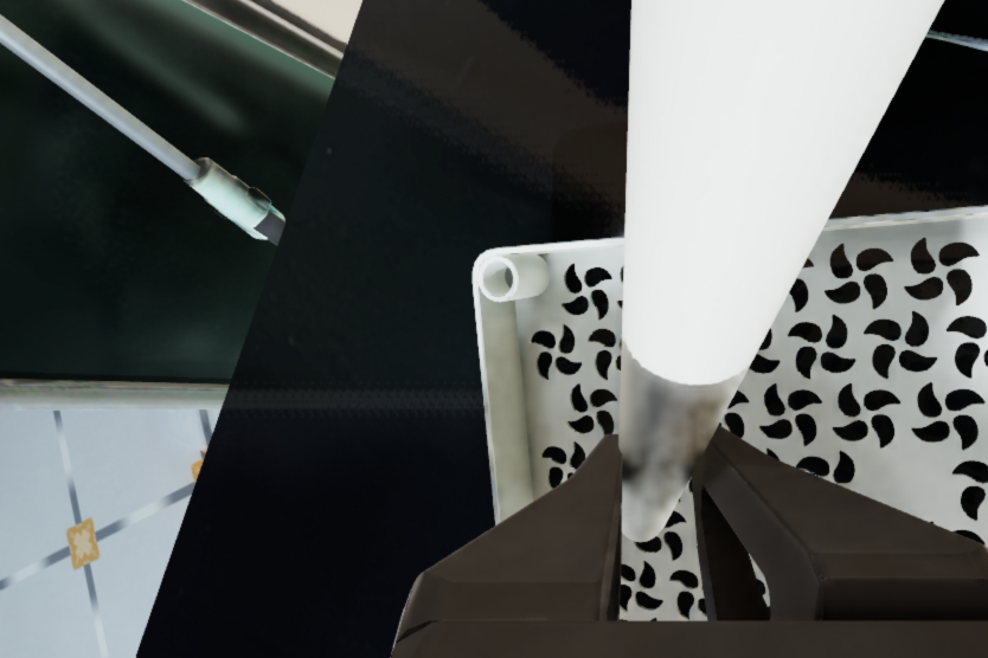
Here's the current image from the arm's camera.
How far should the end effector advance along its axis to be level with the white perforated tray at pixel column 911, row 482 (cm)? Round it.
About 11 cm, forward only.
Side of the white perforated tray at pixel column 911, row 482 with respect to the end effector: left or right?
For the white perforated tray at pixel column 911, row 482, it's right.
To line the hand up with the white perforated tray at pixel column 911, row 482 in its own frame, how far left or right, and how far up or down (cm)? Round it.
Aligning the claw with the white perforated tray at pixel column 911, row 482 in the tool frame takes 10 cm to the right and 9 cm down.
